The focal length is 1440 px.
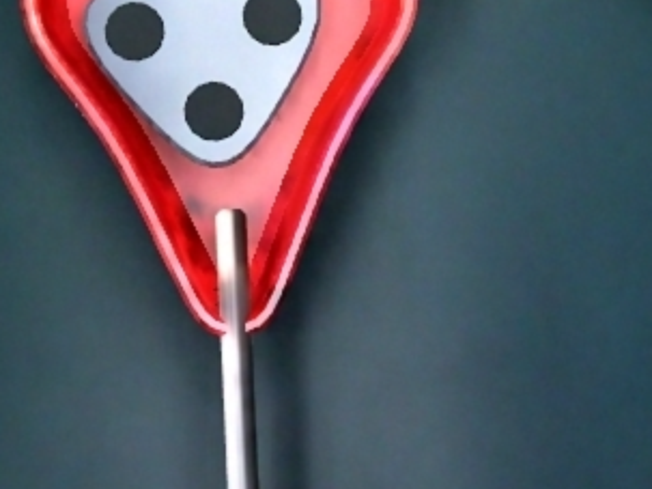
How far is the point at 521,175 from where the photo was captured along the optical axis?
0.161 metres

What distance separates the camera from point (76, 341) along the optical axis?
0.155 m

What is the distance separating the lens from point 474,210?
160mm

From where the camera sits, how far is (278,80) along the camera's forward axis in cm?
15.4

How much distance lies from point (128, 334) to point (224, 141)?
0.024 m

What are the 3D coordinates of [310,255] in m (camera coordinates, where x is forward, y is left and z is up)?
(0.158, 0.002, -0.001)

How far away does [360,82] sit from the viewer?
152mm

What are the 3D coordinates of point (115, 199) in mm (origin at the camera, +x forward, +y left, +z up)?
(157, 23, 5)

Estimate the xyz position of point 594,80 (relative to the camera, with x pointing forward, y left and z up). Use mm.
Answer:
(162, -30, 18)

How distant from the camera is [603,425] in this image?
0.523 ft

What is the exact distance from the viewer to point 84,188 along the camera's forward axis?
15.7 centimetres

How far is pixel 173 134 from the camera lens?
15.3 centimetres

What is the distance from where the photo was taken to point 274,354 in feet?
0.515

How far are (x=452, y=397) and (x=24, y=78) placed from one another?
2.31 inches
